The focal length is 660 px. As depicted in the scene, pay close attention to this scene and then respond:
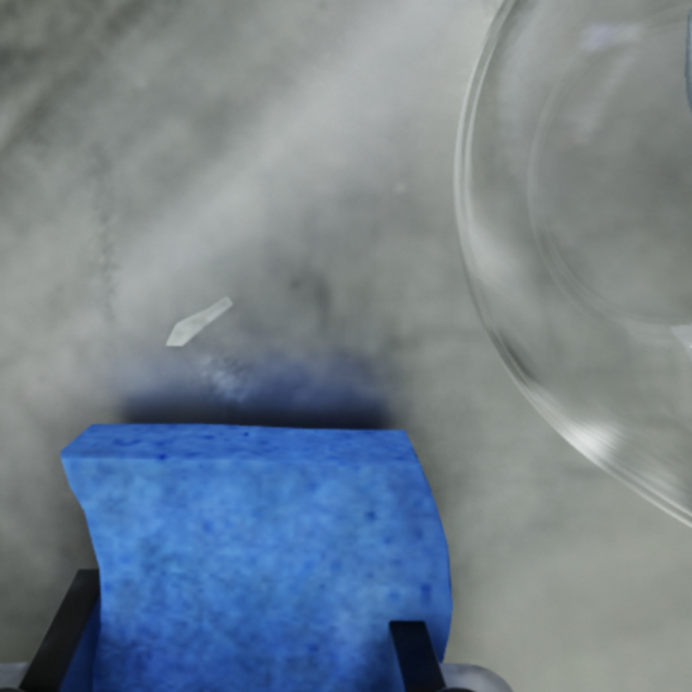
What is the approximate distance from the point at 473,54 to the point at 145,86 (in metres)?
0.07

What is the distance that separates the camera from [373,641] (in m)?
0.13

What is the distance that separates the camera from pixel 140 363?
14.7 centimetres

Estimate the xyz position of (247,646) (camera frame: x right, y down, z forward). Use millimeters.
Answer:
(-20, 57, 129)

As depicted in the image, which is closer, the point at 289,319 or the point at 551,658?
the point at 289,319

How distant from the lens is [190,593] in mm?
127

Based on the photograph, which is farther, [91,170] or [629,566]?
[629,566]

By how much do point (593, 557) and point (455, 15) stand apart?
0.13m

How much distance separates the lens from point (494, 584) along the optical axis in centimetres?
17.0

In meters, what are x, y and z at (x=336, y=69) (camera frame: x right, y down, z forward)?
(-0.002, -0.059, 0.137)

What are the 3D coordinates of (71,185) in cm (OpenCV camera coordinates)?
(-6.0, -3.5, 13.6)

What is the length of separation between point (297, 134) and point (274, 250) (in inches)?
1.01

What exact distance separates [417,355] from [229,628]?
6.9 cm

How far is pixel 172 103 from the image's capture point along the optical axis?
0.441 feet

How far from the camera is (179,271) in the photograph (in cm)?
14.3

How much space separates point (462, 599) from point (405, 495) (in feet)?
0.19

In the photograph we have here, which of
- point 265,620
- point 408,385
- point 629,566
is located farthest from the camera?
point 629,566

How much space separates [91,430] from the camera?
135 mm

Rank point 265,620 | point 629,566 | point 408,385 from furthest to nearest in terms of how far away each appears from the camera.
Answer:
point 629,566 → point 408,385 → point 265,620

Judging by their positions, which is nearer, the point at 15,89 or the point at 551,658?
the point at 15,89

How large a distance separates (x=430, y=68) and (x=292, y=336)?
0.07 meters

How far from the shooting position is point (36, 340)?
0.468ft

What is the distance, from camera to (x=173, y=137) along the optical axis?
136 millimetres
